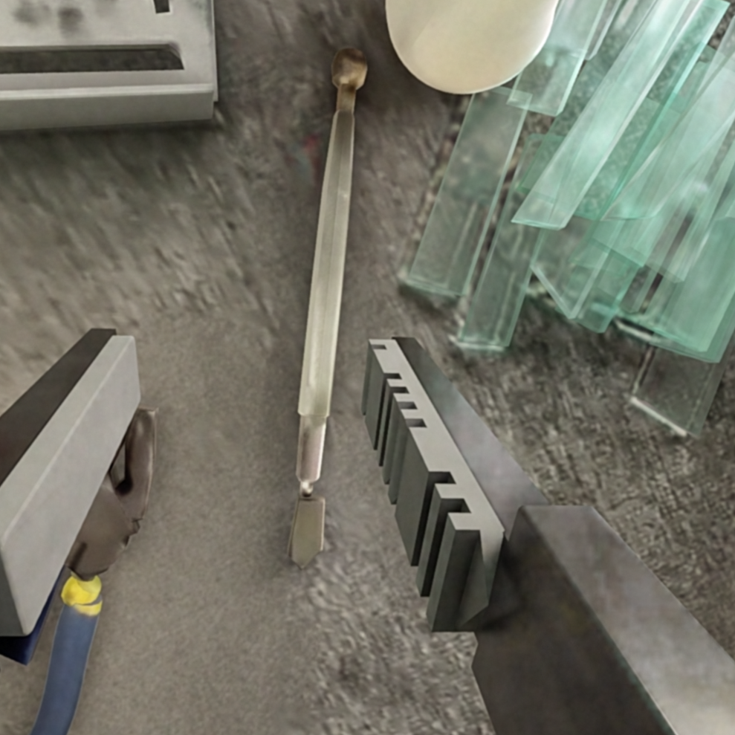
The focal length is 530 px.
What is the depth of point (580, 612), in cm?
3.2
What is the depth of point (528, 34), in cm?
17.1
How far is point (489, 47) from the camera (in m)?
0.172
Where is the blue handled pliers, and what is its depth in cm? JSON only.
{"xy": [72, 653], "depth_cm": 18.5}
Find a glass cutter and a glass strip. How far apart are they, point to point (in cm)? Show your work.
Glass cutter: pixel (313, 426), depth ≈ 19.0 cm
Glass strip: pixel (447, 224), depth ≈ 19.6 cm
Offset across the image ≈ 8.9 cm
Depth offset = 19.6 − 19.0 = 0.6 cm
Total distance = √(offset across the image² + depth offset²) = √(8.9² + 0.6²) = 8.9 cm
